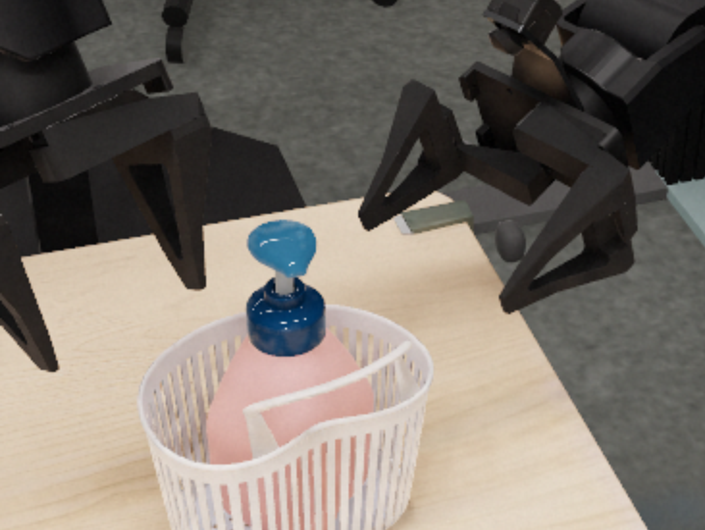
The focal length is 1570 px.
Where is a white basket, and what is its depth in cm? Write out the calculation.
Position in the image: (191, 502)
Edge pixels: (158, 476), (427, 399)
Span in the image = sqrt((427 - 158)**2 + (476 - 399)**2) = 280 px
Physical span ~ 13.1 cm
Depth = focal length * physical span / span in the image = 1570 * 13.1 / 280 = 73.5 cm
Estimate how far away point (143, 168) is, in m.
0.692
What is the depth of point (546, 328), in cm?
189.8
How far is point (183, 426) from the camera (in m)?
0.798
